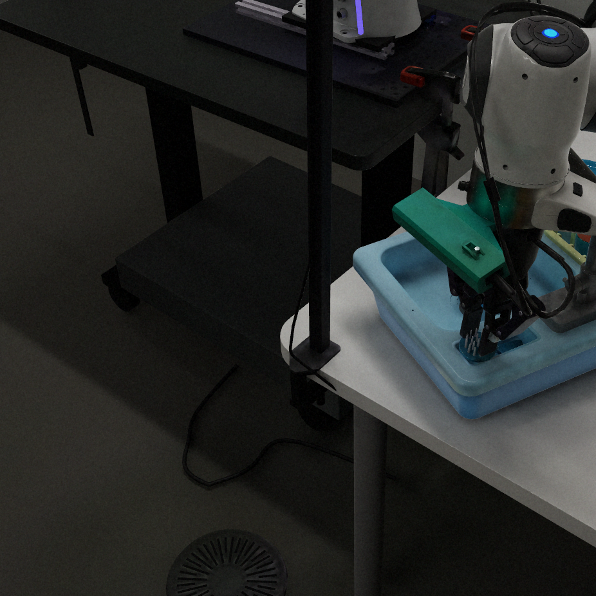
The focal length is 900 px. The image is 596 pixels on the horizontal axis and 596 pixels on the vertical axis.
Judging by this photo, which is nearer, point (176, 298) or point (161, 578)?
point (161, 578)

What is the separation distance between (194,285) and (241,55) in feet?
1.933

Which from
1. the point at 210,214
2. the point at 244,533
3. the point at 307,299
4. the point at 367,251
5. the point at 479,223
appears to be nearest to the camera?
the point at 479,223

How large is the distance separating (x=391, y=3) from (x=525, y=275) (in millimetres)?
708

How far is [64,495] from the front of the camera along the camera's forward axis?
180.0 cm

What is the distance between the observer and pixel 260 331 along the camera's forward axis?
1840 mm

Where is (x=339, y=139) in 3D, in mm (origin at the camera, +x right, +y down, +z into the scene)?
(61, -231, 1313)

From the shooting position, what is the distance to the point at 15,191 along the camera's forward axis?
2.608 metres

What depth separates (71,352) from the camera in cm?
210.3

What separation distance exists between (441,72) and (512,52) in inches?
24.16

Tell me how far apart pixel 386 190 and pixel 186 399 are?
2.185 ft

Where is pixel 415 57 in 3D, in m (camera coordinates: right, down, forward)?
(0.191, -0.390, 1.462)

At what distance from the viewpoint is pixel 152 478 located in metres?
1.822

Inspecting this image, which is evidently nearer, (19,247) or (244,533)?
(244,533)

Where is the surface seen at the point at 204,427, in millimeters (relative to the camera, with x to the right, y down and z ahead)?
(-198, 274, 1917)

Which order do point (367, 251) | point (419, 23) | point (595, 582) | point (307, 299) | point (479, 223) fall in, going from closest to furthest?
1. point (479, 223)
2. point (367, 251)
3. point (419, 23)
4. point (595, 582)
5. point (307, 299)

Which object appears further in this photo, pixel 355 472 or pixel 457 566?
pixel 457 566

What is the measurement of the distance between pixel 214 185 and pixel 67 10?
0.935 metres

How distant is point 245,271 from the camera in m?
1.984

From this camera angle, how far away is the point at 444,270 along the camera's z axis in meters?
1.195

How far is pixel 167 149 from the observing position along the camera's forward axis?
206.7cm

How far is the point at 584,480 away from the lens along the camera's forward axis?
38.77 inches

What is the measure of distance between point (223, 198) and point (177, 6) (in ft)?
1.941
